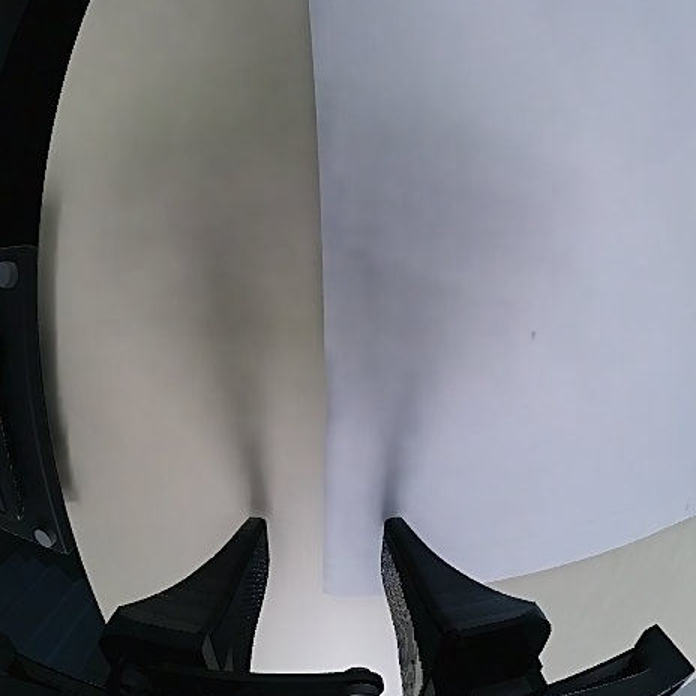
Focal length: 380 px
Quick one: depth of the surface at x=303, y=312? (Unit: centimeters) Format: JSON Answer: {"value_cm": 12.0}
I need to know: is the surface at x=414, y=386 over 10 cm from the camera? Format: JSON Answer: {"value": true}
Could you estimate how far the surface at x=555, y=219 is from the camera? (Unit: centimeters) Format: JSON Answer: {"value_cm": 11.7}
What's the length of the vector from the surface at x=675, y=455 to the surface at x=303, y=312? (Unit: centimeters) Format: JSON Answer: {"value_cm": 19.2}
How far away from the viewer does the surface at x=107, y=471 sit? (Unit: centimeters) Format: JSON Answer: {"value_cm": 12.6}
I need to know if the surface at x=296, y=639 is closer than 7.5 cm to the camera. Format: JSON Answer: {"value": false}
